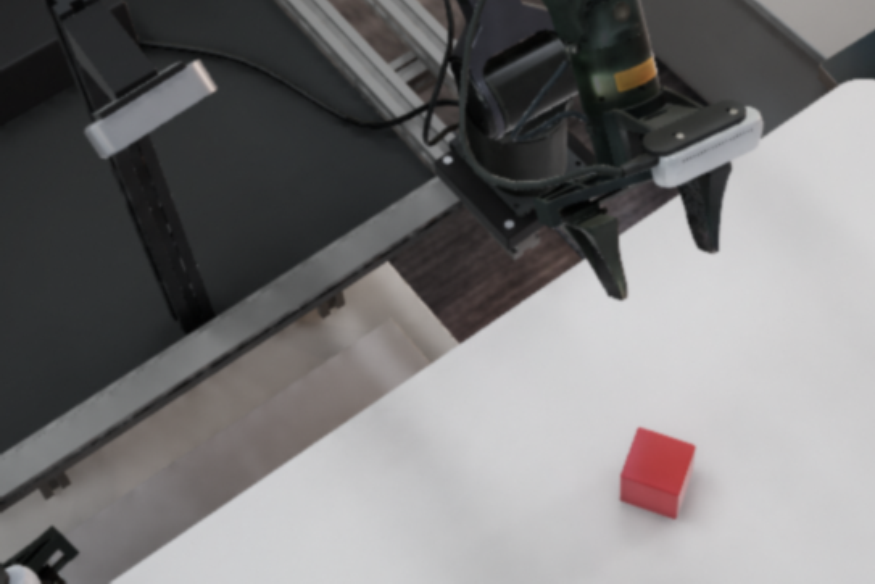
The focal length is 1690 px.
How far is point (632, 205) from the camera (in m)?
2.476
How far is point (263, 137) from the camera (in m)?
1.593
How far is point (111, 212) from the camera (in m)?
1.552
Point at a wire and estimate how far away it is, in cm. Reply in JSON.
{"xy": [187, 49], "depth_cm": 164.9}
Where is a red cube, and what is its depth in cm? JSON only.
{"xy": [658, 492], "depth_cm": 136.4}
